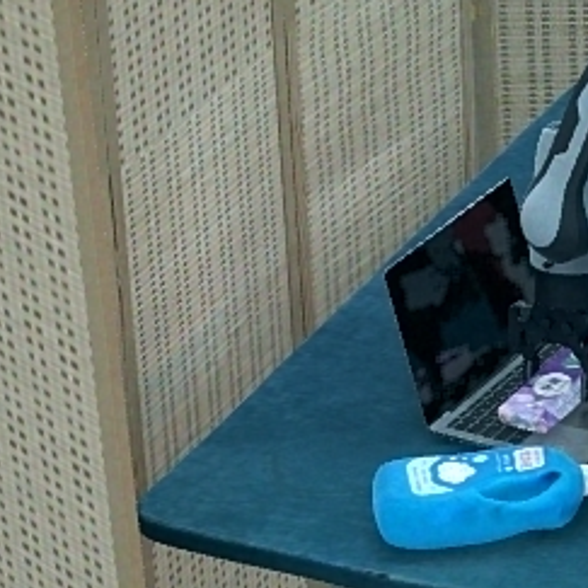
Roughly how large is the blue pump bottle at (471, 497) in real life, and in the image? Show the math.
Actual size ≈ 24.4 cm
Edges: (373, 508), (585, 485)
Size in pixels = √((585 - 373)² + (508 - 485)²) = 213 px
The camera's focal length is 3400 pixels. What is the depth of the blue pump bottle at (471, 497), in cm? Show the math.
Depth = focal length · actual size / size in pixels = 3400 · 24.4 / 213 = 389.5 cm
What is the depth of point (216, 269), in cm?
468.6
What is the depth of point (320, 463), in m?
4.056
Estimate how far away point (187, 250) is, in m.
4.599
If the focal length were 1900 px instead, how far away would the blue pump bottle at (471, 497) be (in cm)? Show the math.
Depth = focal length · actual size / size in pixels = 1900 · 24.4 / 213 = 217.7 cm
